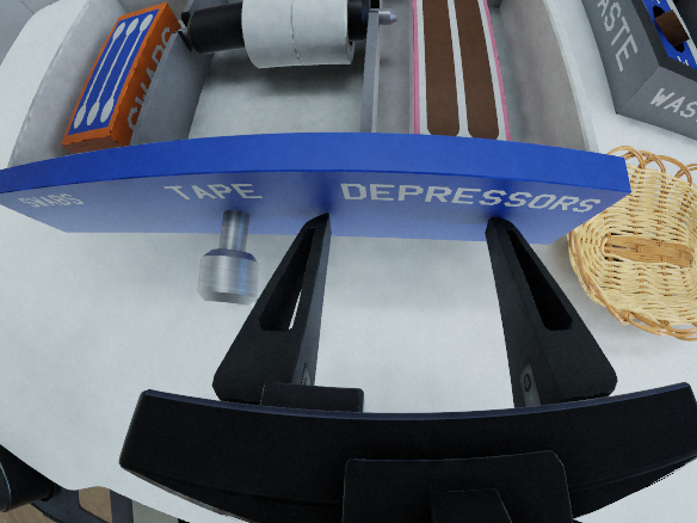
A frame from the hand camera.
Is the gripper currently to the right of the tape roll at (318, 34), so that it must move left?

yes

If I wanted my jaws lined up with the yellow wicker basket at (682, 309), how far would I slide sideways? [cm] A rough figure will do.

right: 19 cm

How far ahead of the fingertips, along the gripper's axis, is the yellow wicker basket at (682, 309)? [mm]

17 mm

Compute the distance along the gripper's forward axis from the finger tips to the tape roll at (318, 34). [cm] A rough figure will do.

6 cm

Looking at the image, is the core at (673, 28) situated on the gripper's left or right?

right

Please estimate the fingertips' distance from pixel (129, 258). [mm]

224 mm

